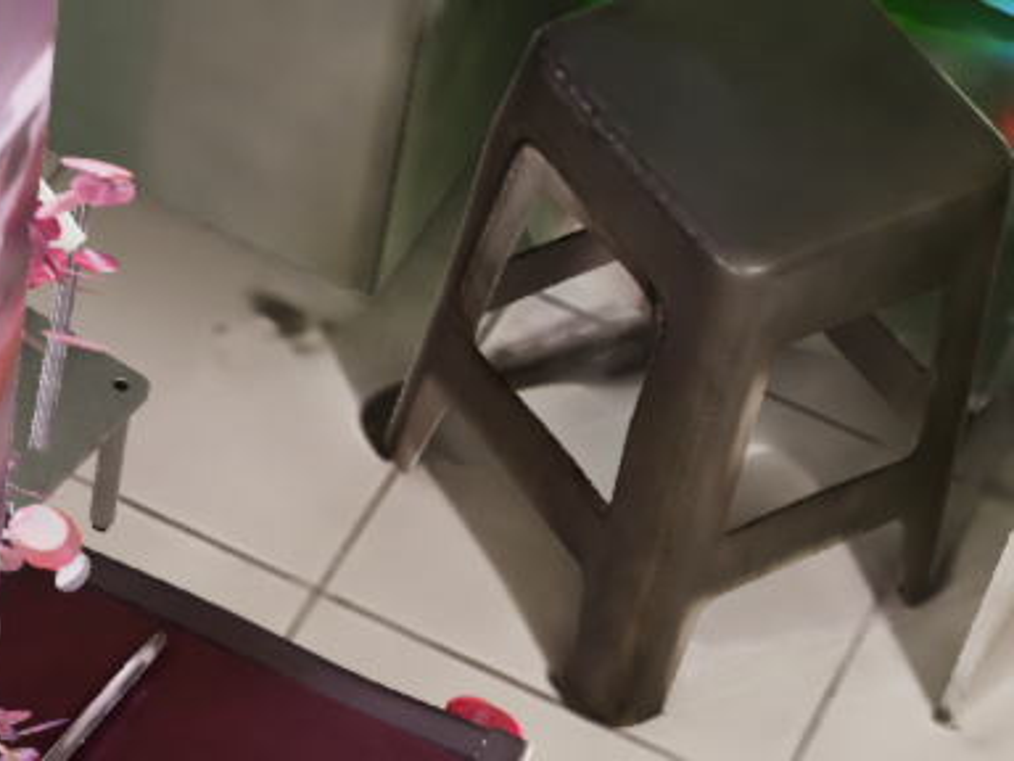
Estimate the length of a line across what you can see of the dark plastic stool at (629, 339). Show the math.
Actual size ≈ 42.3 cm
Edges: (436, 299), (966, 409)
Apparent size = √((966 - 436)² + (409 - 299)²) = 541 px
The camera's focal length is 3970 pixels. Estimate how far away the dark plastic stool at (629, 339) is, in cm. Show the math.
Depth = focal length × actual size / apparent size = 3970 × 42.3 / 541 = 310.4 cm
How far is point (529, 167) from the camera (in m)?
3.00
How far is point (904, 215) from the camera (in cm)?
289.4
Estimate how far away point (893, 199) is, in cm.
289.8
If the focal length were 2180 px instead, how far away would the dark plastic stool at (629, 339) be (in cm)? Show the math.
Depth = focal length × actual size / apparent size = 2180 × 42.3 / 541 = 170.5 cm
